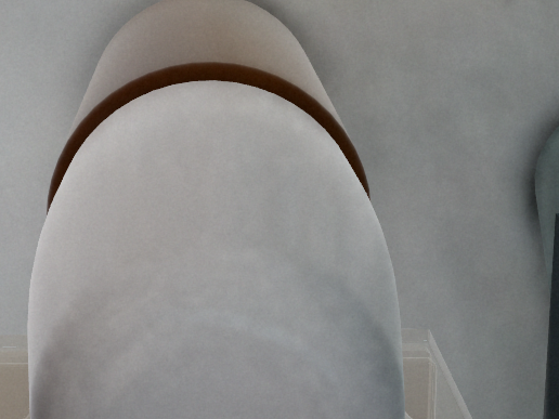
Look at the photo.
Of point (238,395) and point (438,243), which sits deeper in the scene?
point (438,243)
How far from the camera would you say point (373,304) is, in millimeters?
80 millimetres
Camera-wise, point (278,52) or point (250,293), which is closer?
point (250,293)
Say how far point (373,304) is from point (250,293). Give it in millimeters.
10 millimetres
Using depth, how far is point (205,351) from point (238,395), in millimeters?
3 millimetres
